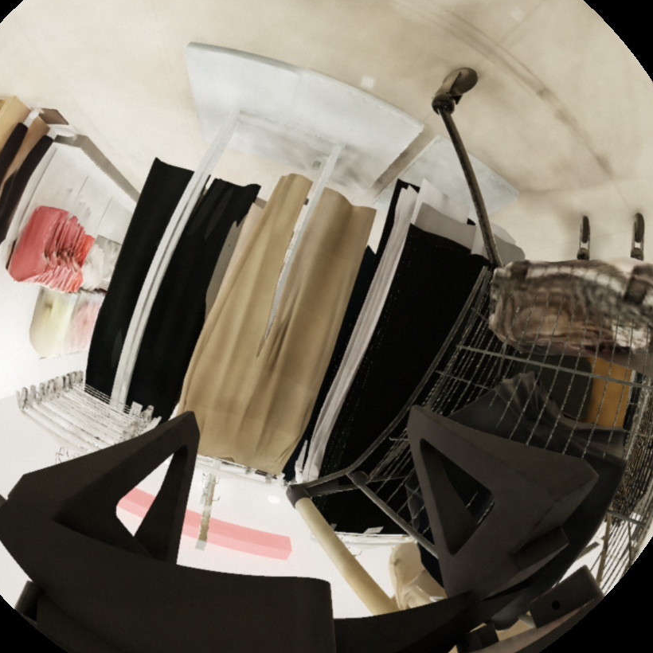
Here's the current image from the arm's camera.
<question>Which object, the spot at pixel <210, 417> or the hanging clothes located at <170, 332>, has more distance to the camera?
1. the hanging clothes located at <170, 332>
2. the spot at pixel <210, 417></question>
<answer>1.</answer>
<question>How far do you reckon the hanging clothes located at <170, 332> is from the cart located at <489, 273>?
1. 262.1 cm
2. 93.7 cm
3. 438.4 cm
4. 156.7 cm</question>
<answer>2.</answer>
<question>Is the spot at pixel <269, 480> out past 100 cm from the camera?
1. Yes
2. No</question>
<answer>2.</answer>
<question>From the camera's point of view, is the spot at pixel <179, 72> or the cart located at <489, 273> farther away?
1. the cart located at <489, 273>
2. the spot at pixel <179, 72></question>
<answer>2.</answer>
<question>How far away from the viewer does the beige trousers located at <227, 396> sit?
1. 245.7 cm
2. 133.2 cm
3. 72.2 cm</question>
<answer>3.</answer>
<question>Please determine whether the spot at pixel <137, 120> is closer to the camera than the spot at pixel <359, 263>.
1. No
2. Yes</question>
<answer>1.</answer>
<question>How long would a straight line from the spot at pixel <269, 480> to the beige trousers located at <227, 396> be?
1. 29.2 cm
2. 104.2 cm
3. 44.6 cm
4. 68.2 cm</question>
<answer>1.</answer>
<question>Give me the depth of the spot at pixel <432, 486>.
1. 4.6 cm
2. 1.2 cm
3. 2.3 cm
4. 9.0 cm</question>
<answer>4.</answer>
